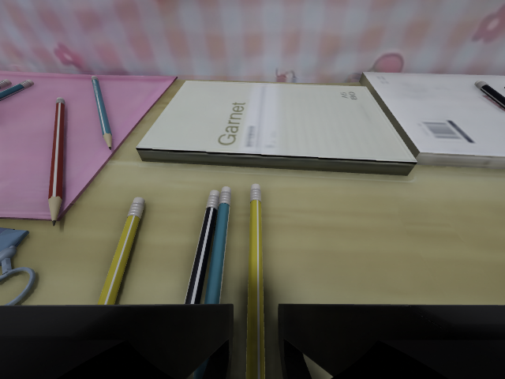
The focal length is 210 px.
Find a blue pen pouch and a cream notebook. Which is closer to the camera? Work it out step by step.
Blue pen pouch: pixel (12, 236), depth ≈ 11.9 cm
Cream notebook: pixel (278, 142), depth ≈ 16.6 cm
Compare the depths: 11.9 < 16.6
Closer to the camera: blue pen pouch
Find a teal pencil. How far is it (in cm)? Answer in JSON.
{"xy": [224, 199], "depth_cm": 13.5}
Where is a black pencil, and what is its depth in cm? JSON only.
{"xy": [204, 245], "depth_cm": 11.3}
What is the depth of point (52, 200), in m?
0.13
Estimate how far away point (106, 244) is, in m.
0.12
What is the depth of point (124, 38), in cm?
26.1
